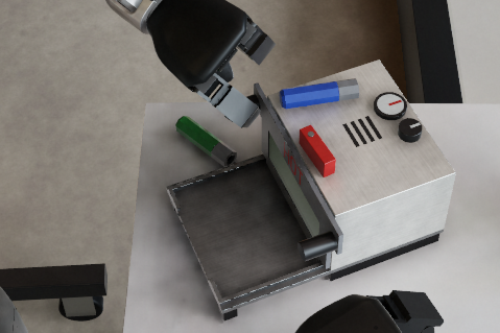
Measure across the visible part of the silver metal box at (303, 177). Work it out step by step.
True size ≈ 26.0 cm
Endpoints: (181, 224), (427, 131)
Apparent size = √((427 − 181)² + (224 − 131)²) = 263 px
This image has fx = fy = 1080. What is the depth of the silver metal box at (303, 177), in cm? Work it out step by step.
Depth = focal length × true size / apparent size = 1080 × 26.0 / 263 = 106.8 cm
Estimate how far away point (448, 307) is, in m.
1.041
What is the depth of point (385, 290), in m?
1.054
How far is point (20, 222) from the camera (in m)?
1.998
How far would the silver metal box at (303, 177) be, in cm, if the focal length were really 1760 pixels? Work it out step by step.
Depth = focal length × true size / apparent size = 1760 × 26.0 / 263 = 174.0 cm
